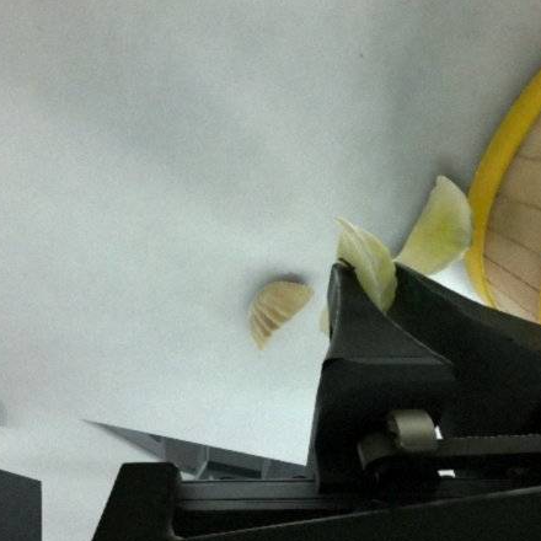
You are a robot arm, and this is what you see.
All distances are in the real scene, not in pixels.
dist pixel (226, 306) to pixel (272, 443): 177 millimetres
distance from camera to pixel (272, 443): 281 millimetres
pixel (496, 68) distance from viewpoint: 116 millimetres
